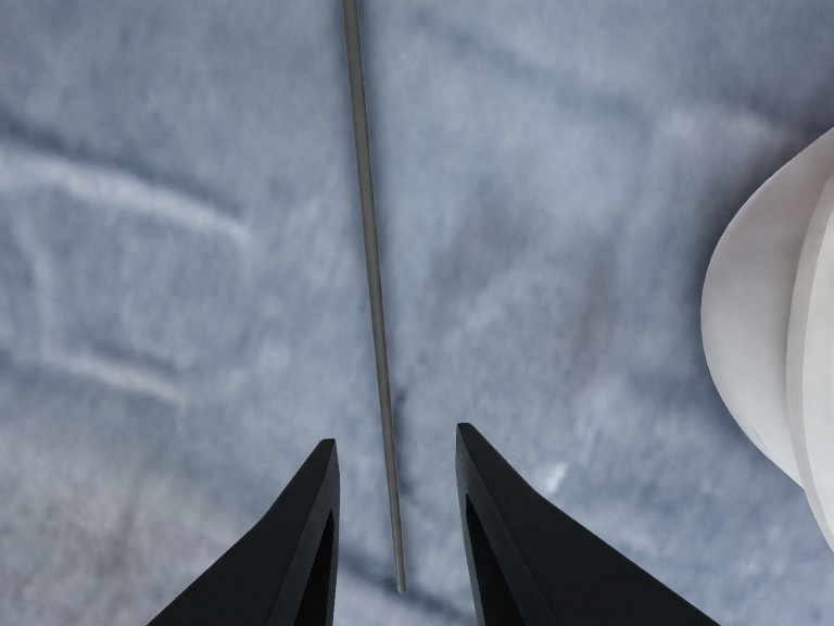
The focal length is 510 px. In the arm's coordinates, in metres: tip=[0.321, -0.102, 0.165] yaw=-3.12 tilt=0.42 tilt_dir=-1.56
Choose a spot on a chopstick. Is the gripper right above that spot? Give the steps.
Chopstick: at (351, 52)
Spot straight below the gripper: (392, 369)
Error right in the image ≈ -0.009 m
Error up in the image ≈ 0.122 m
Image right, in the arm's axes = (cos(yaw), sin(yaw)) = (cos(-3.12), sin(-3.12)) = (-1.000, -0.022)
Image up, in the arm's axes = (-sin(yaw), cos(yaw)) = (0.022, -1.000)
Move = error right × image right + error up × image up = -0.009 × (-1.000, -0.022) + 0.122 × (0.022, -1.000) = (0.012, -0.122) m
New position = tip + move = (0.321, -0.102) + (0.012, -0.122) = (0.333, -0.224) m
Distance to move = √(0.012² + (-0.122)²) = 0.123 m
Lined up (within 0.02 m)? 0.123 ≥ 0.02, so no
